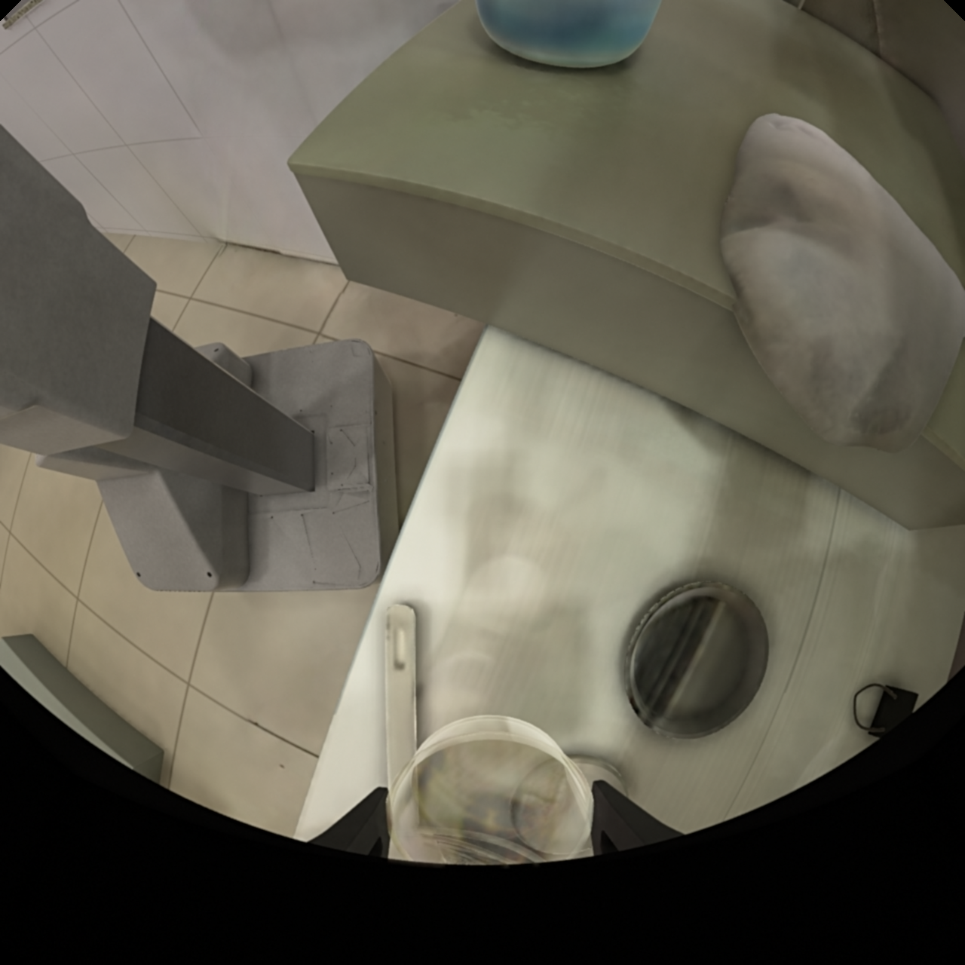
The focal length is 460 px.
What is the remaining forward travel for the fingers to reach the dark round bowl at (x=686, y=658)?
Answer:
About 0.117 meters
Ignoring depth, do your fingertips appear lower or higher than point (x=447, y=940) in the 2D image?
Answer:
Higher
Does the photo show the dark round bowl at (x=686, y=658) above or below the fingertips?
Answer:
Above
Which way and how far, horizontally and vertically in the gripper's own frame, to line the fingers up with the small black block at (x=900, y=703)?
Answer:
Right by 0.292 meters, down by 0.076 meters
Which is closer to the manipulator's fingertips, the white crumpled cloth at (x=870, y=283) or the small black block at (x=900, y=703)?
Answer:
The white crumpled cloth
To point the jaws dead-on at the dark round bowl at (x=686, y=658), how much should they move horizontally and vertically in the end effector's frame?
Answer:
Right by 0.110 meters, down by 0.020 meters
